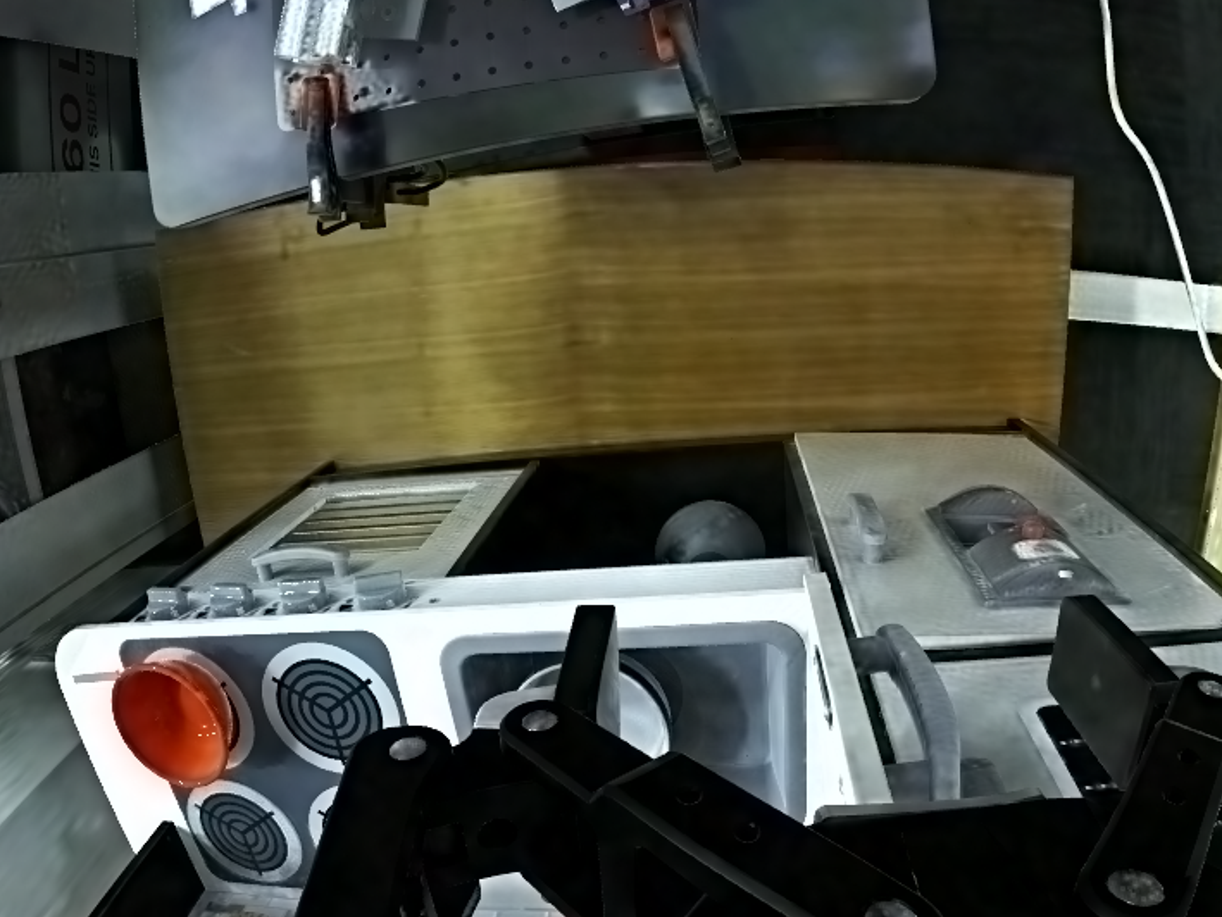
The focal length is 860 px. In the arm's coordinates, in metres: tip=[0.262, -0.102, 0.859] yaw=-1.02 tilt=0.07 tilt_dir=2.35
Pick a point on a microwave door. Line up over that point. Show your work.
Microwave door: pixel (933, 724)
Where the gripper would land: (740, 291)
Offset right in the picture ≈ 0.040 m
Offset up in the picture ≈ -0.061 m
Picture right, in the arm's axes = (cos(yaw), sin(yaw)) = (cos(-1.02), sin(-1.02)) = (0.523, -0.852)
Picture up, in the arm's axes = (-sin(yaw), cos(yaw)) = (0.852, 0.523)
Move = offset right * picture right + offset up * picture up = 0.040 * (0.523, -0.852) + (-0.061) * (0.852, 0.523) = (-0.031, -0.066) m
Target = tip + move = (0.262, -0.102) + (-0.031, -0.066) = (0.231, -0.168) m
Length of the move = sqrt((-0.031)^2 + (-0.066)^2) = 0.073 m
Lined up before the move (within 0.02 m)? 0.073 >= 0.02, so no
